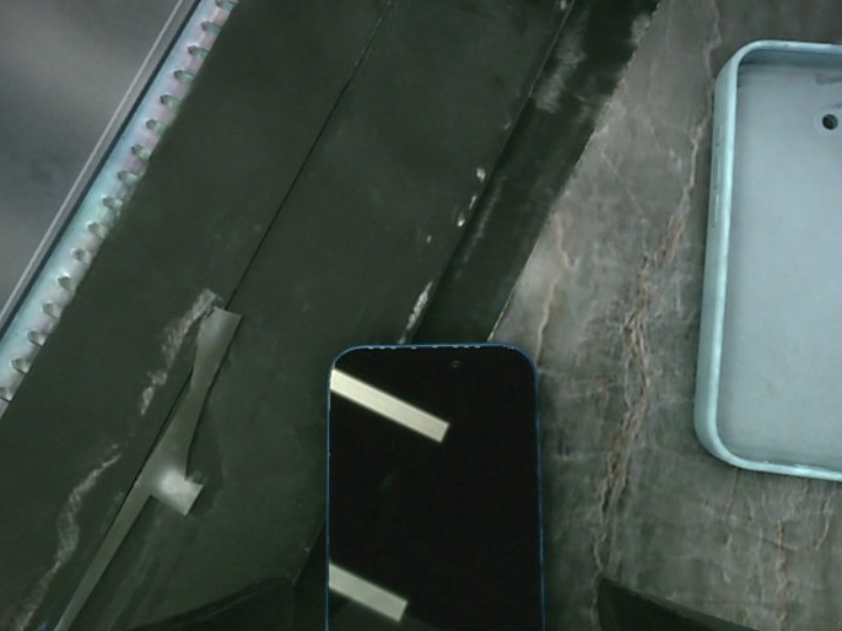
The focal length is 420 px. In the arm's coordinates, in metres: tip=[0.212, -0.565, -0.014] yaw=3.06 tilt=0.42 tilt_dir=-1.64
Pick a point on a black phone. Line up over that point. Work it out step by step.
Black phone: pixel (427, 456)
Where the gripper would land: (446, 532)
Offset right in the picture: about -0.006 m
Offset up in the picture: about 0.025 m
Picture right, in the arm's axes = (cos(yaw), sin(yaw)) = (cos(3.06), sin(3.06)) = (-0.997, 0.082)
Picture up, in the arm's axes = (-sin(yaw), cos(yaw)) = (-0.082, -0.997)
Move = offset right * picture right + offset up * picture up = -0.006 * (-0.997, 0.082) + 0.025 * (-0.082, -0.997) = (0.004, -0.025) m
Target = tip + move = (0.212, -0.565) + (0.004, -0.025) = (0.216, -0.590) m
Length of the move = sqrt(0.004^2 + (-0.025)^2) = 0.025 m
Lined up before moving (within 0.02 m)? 0.025 >= 0.02, so no
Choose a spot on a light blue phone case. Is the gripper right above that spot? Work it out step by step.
Light blue phone case: pixel (786, 390)
Where the gripper would land: (446, 532)
Offset right in the picture: about 0.119 m
Offset up in the picture: about 0.045 m
Picture right, in the arm's axes = (cos(yaw), sin(yaw)) = (cos(3.06), sin(3.06)) = (-0.997, 0.082)
Picture up, in the arm's axes = (-sin(yaw), cos(yaw)) = (-0.082, -0.997)
Move = offset right * picture right + offset up * picture up = 0.119 * (-0.997, 0.082) + 0.045 * (-0.082, -0.997) = (-0.122, -0.035) m
Target = tip + move = (0.212, -0.565) + (-0.122, -0.035) = (0.090, -0.600) m
Length of the move = sqrt((-0.122)^2 + (-0.035)^2) = 0.127 m
Lined up (within 0.02 m)? 0.127 >= 0.02, so no
